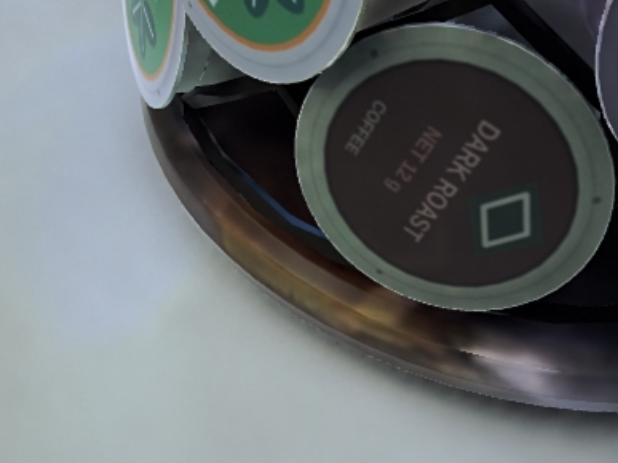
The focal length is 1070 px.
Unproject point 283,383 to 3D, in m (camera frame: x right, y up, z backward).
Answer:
(-0.005, -0.029, -0.205)

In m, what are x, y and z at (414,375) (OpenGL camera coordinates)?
(0.020, -0.028, -0.207)

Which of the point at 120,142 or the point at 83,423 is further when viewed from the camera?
the point at 120,142

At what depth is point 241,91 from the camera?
0.196 metres

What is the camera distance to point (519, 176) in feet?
0.524

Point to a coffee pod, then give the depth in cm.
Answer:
(479, 179), 16.2 cm

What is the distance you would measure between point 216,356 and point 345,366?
2.5cm

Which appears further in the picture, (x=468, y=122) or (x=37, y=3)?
(x=37, y=3)

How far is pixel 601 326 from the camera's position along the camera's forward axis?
0.193 meters

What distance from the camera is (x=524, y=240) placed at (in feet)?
0.545

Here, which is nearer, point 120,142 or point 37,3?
point 120,142

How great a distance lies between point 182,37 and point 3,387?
0.073m

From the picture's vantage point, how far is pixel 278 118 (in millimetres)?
232

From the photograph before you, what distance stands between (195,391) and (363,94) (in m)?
0.071

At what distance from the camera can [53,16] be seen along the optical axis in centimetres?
28.7

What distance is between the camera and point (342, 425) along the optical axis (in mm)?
198

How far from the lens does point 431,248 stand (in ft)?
0.568

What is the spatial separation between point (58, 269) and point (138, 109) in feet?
0.174
